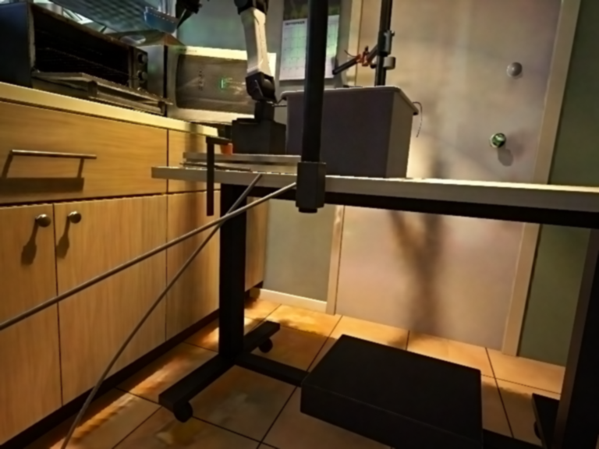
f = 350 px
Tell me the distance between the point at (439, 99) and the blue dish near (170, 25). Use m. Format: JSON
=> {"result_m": 1.18}
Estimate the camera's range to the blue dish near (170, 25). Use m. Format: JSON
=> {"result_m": 1.23}
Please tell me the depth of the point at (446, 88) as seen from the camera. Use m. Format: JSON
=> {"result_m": 1.62}
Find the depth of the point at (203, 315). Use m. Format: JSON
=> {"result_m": 1.52}
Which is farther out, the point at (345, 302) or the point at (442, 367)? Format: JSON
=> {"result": "point at (345, 302)"}
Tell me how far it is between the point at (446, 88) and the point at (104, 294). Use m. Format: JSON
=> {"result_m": 1.62}
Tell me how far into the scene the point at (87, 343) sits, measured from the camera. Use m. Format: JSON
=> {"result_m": 0.99}
